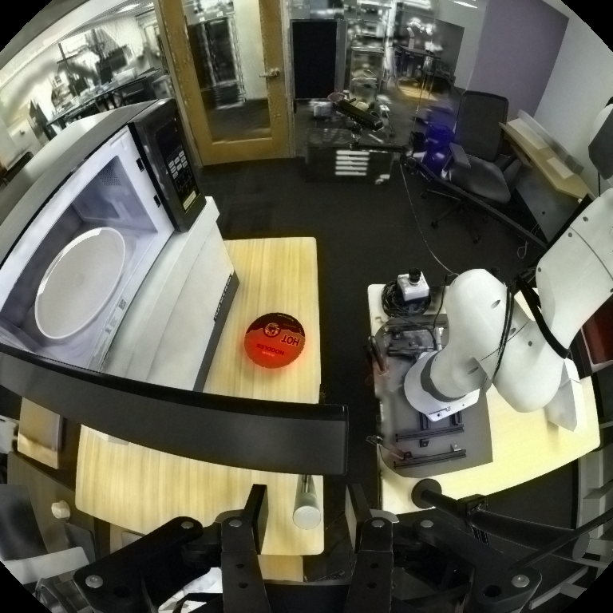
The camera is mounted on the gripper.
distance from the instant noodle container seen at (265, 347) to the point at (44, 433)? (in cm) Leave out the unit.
97.9

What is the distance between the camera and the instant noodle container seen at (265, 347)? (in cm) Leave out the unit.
62.4

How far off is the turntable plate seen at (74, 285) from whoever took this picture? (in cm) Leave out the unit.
38.1

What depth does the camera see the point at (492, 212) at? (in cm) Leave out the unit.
58.5

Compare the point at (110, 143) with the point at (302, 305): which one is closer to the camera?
point at (110, 143)

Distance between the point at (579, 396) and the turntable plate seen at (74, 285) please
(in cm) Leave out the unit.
127.6

